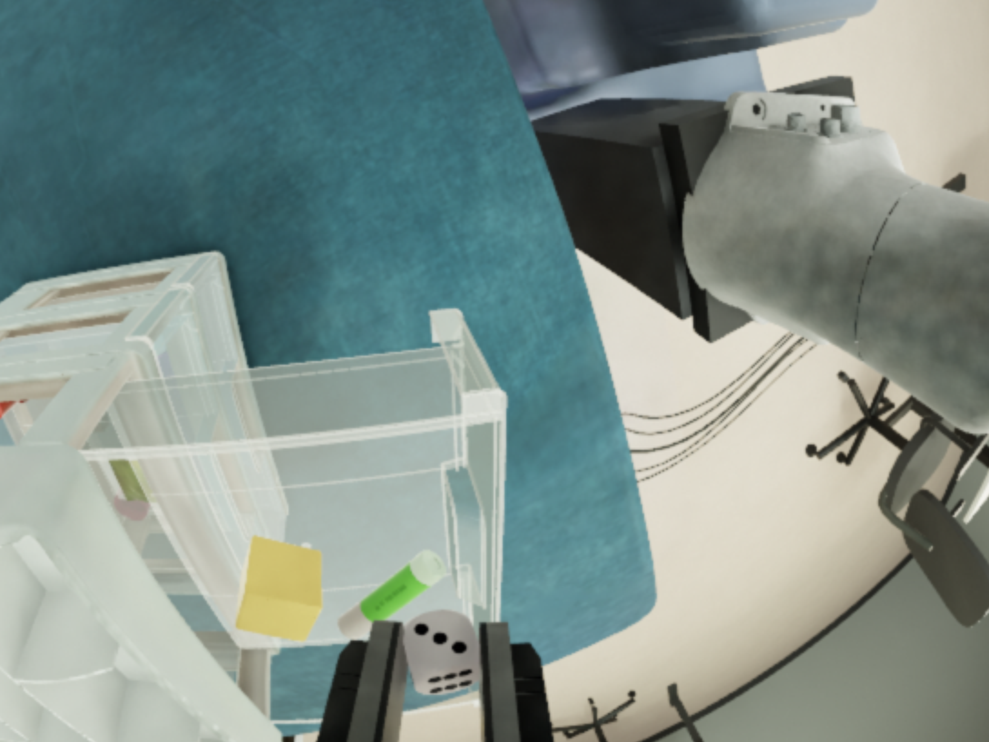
1. Compute the depth of the green tube located at (392, 594) in camera coordinates. (Unit: cm) Answer in JSON.
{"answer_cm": 20.6}
2. Compute the distance along the gripper's forward axis from the finger tips to the yellow cube. (Unit: cm) Answer in JSON.
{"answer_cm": 7.1}
3. Which direction, left or right, aligns the end effector with the green tube located at (392, 594)? Answer in JSON.
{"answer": "left"}
4. Do I correct left or right to get aligned with the yellow cube? Answer in JSON.
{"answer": "left"}
